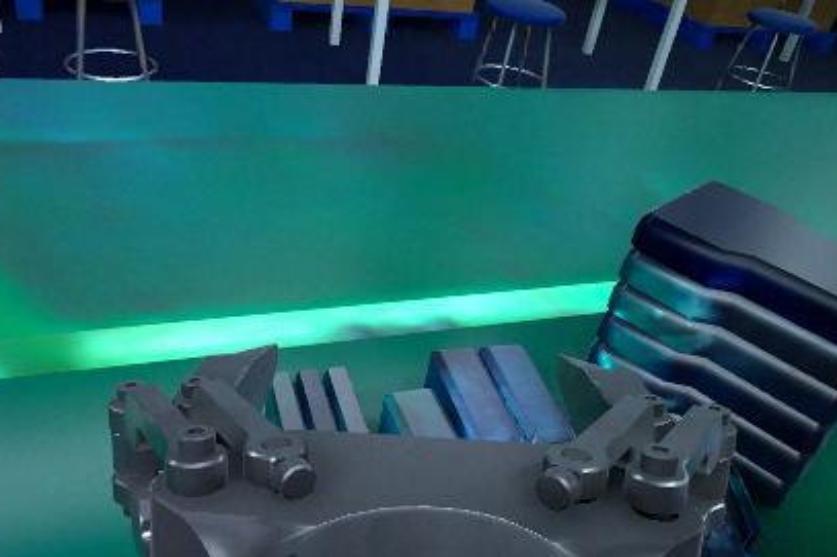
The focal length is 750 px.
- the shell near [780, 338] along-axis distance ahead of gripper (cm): 17.3
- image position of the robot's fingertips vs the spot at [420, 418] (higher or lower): higher
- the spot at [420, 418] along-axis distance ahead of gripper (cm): 15.4
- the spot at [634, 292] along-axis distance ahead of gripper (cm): 22.5
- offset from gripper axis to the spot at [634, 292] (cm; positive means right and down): (13.7, 3.3)
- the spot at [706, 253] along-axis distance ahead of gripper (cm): 18.9
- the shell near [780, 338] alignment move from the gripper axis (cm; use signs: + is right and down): (20.3, 4.6)
